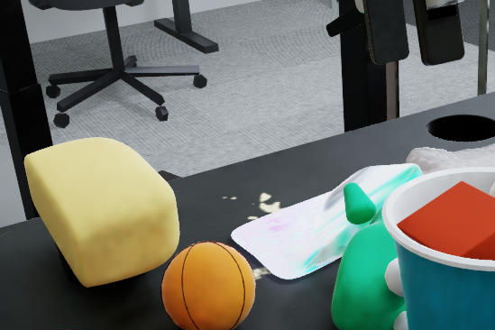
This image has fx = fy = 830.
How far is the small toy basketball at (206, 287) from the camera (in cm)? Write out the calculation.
Physical span ≈ 5.8 cm
Opposite edges: (166, 267), (250, 309)
Apparent span = √((250 − 166)² + (309 − 267)²) = 94 px
Distance = focal length × physical span ÷ apparent span = 830 × 5.8 ÷ 94 = 51.2 cm
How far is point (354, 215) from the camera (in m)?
0.564
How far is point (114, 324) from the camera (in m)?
0.550
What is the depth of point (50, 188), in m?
0.562
